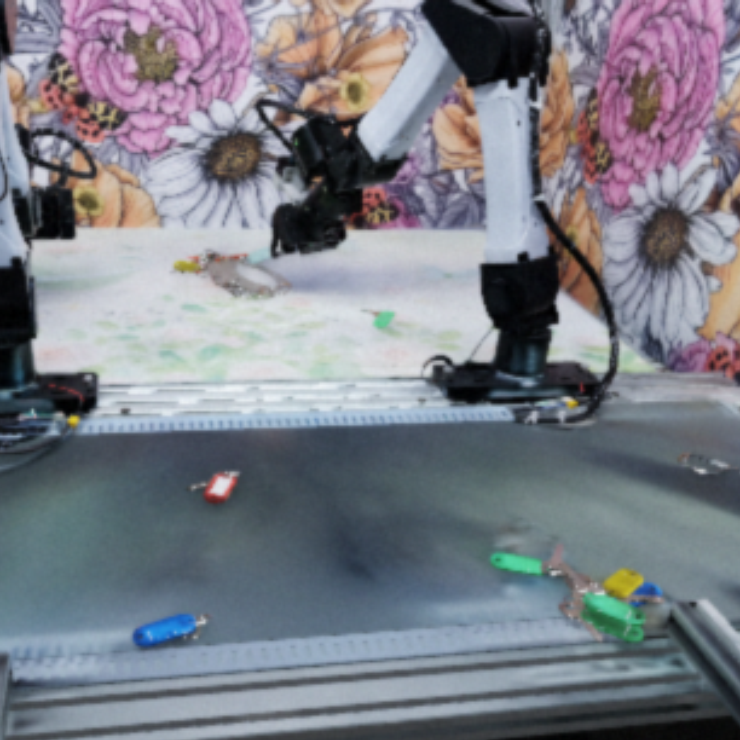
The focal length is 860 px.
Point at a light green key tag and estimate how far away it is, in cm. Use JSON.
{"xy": [622, 615], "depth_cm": 69.3}
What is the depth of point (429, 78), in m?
1.010
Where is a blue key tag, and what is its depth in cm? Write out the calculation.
Pixel: (160, 627)
Edges: (133, 636), (205, 623)
Size in the image = sqrt((205 - 133)^2 + (636 - 623)^2) = 73 px
Actual size ≈ 5.5 cm
Depth = focal length * actual size / size in the image = 860 * 5.5 / 73 = 64.8 cm
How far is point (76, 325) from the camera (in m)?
1.195
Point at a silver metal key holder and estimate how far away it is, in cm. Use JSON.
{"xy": [223, 274], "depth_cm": 138.3}
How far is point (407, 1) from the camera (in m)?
1.548
